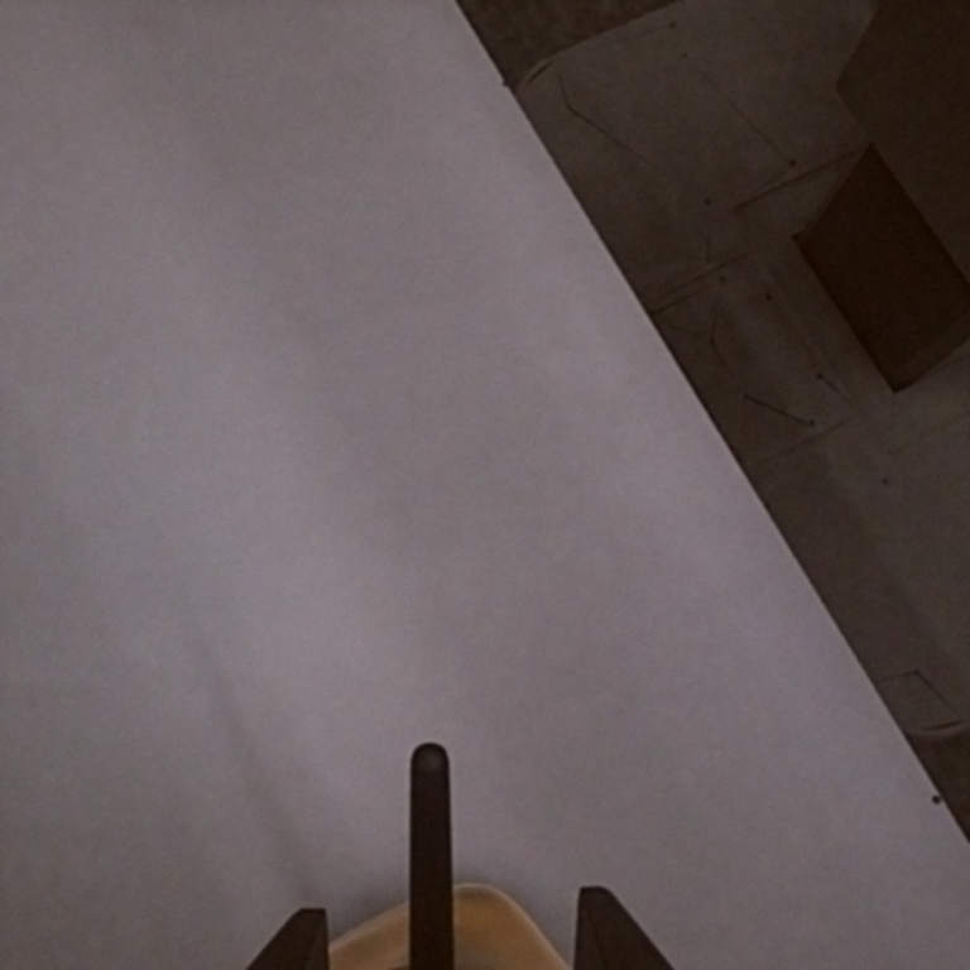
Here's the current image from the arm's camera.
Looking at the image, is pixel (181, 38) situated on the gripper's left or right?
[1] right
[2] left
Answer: [2]
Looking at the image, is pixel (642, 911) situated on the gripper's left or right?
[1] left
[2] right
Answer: [2]
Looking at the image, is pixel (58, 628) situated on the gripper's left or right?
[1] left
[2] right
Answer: [1]
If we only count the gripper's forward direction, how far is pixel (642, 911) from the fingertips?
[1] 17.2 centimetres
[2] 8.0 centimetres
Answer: [2]
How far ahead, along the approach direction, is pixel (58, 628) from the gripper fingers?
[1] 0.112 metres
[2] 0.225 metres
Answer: [1]
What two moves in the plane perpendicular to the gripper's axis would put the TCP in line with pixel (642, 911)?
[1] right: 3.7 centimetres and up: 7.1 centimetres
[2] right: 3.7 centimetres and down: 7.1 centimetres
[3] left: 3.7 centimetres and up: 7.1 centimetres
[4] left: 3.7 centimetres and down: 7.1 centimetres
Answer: [2]
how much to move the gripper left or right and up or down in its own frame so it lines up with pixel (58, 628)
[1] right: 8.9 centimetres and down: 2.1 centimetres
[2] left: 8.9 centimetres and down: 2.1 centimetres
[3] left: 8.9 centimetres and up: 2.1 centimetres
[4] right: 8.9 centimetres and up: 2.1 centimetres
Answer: [2]
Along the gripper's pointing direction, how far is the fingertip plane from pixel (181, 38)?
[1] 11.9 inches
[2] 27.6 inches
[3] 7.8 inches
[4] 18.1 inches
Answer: [3]
